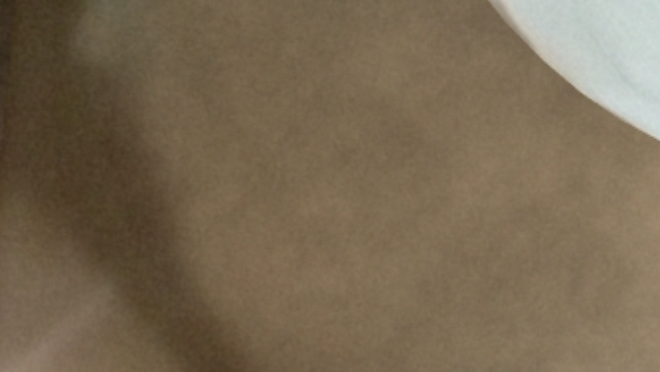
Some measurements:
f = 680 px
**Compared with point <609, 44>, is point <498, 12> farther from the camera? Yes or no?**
yes

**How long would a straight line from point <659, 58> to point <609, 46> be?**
roughly 12 millimeters

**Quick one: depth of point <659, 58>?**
roughly 56 millimeters

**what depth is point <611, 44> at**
roughly 66 millimeters

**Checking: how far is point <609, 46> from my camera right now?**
roughly 67 millimeters

